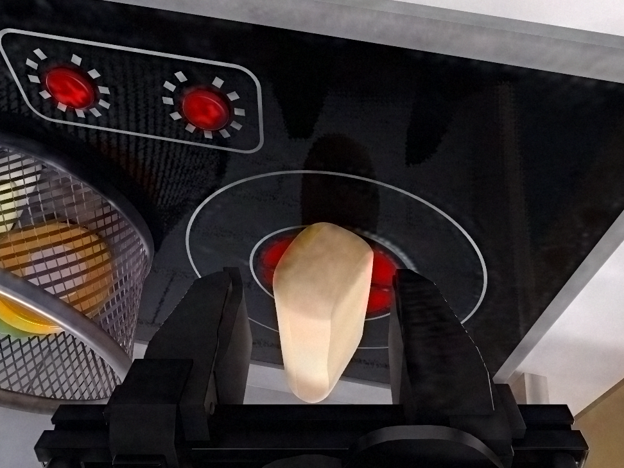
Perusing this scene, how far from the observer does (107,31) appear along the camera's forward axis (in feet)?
0.400

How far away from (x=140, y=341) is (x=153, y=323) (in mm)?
24

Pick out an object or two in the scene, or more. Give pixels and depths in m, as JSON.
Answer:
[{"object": "beige elongated block", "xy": [309, 284], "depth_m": 0.136}]

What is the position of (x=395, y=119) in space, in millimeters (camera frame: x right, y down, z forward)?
(21, -29, 126)

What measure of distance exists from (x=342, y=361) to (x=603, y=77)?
12.1cm

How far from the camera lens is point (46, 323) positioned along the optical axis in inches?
6.64

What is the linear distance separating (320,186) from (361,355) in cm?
10.9

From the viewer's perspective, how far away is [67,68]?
133 mm

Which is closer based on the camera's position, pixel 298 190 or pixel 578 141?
pixel 578 141

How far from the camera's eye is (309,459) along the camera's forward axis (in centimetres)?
8.4

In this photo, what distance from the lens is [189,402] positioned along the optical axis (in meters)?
0.093

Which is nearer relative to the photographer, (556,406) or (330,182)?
(556,406)

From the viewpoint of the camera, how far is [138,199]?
0.563 ft

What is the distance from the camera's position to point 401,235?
0.528ft

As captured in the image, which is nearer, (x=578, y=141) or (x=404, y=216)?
(x=578, y=141)

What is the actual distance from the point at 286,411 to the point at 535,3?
96 millimetres

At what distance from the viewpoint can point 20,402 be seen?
0.200 meters

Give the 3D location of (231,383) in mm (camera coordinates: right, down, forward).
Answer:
(-17, 31, 109)
